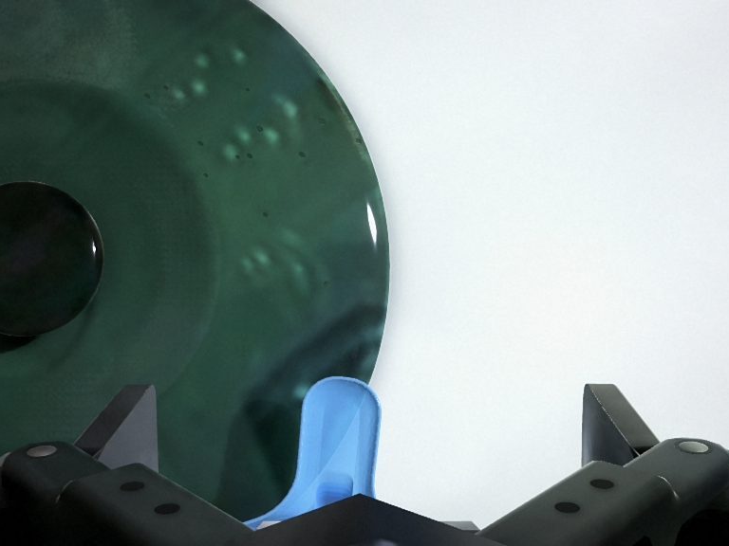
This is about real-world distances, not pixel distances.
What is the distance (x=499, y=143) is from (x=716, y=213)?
8.6 centimetres

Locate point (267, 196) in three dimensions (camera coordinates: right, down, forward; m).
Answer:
(-0.035, -0.028, 0.343)

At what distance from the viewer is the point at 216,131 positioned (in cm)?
34.4

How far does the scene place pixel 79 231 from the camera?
1.038 feet

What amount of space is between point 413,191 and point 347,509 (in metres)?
0.29

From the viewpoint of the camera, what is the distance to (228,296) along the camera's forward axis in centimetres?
33.8

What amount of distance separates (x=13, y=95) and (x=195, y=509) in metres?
0.27

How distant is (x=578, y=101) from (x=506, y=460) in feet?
0.45

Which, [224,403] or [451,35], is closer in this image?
[224,403]

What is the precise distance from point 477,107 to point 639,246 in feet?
0.26

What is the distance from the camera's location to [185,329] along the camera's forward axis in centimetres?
33.9

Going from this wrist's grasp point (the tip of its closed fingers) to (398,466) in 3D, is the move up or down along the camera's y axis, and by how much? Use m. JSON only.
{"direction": "down", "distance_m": 0.042}

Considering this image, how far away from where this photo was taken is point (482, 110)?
0.36m

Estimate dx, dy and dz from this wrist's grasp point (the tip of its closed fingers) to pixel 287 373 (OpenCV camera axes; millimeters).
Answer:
(-29, 6, 137)

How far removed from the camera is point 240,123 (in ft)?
1.13

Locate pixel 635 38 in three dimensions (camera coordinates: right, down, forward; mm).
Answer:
(103, -90, 361)

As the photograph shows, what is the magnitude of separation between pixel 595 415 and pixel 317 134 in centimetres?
20.0

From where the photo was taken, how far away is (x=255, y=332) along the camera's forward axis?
0.34 metres

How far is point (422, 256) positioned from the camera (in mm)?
355

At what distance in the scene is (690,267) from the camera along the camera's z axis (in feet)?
1.17

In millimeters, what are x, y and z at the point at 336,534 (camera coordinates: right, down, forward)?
(-2, 18, 66)

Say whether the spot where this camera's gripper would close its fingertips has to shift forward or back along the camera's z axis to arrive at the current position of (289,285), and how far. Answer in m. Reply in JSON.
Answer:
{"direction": "forward", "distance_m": 0.137}

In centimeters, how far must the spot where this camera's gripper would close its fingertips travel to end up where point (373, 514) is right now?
13.8
